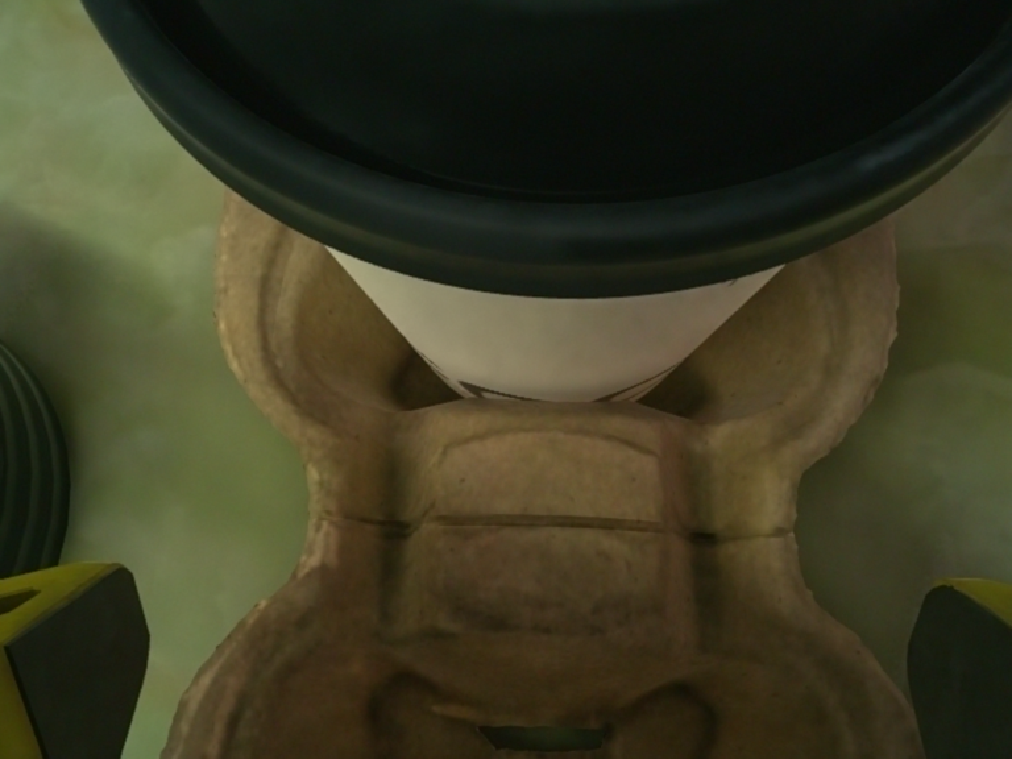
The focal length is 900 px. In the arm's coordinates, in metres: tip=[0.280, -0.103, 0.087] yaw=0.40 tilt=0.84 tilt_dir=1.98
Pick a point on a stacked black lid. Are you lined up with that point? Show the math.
Stacked black lid: pixel (33, 423)
Spot straight below the gripper: (525, 608)
Gap right in the image ≈ -0.093 m
Gap up in the image ≈ 0.033 m
Image right, in the arm's axes = (cos(yaw), sin(yaw)) = (cos(0.40), sin(0.40)) = (0.921, 0.389)
Image up, in the arm's axes = (-sin(yaw), cos(yaw)) = (-0.389, 0.921)
Move = gap right · image right + gap up · image up = -0.093 · (0.921, 0.389) + 0.033 · (-0.389, 0.921) = (-0.098, -0.006) m
Goal = tip + move = (0.280, -0.103) + (-0.098, -0.006) = (0.182, -0.109) m
Distance to move = √((-0.098)² + (-0.006)²) = 0.098 m
Lined up (within 0.02 m)? 0.098 ≥ 0.02, so no
